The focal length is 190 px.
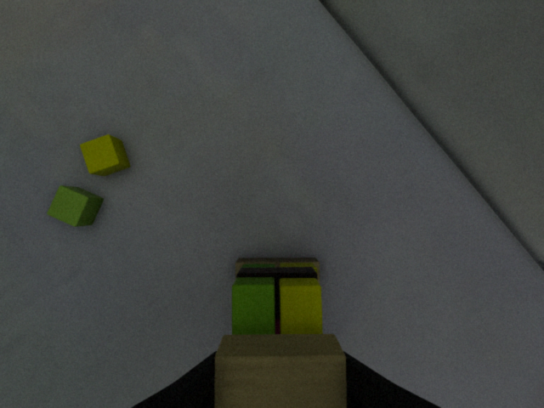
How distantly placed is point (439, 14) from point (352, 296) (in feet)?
0.723

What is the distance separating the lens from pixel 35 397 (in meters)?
0.178

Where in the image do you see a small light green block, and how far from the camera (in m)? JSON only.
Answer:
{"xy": [79, 203], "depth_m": 0.165}

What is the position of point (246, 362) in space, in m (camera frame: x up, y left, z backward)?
(-0.068, 0.011, -0.081)

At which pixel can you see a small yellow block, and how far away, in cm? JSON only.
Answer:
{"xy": [107, 146], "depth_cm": 16.7}

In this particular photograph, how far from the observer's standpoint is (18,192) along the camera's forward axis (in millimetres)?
182

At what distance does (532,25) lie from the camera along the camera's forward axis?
3.89 inches

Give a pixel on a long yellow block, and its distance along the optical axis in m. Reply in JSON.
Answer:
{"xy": [295, 311], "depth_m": 0.118}

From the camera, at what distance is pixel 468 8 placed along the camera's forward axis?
11.3 cm

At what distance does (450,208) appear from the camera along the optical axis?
0.179 meters

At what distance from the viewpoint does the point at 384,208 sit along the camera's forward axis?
17.9 cm

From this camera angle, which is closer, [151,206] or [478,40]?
[478,40]

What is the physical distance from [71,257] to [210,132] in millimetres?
177

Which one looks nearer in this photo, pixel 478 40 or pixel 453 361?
pixel 478 40

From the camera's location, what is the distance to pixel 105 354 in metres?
0.179

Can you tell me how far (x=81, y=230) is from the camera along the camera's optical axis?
0.181m

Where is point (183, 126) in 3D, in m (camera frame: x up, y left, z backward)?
(0.074, 0.085, -0.182)

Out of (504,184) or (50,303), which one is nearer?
(504,184)

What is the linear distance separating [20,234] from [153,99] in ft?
0.592

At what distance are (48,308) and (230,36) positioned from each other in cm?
31.1
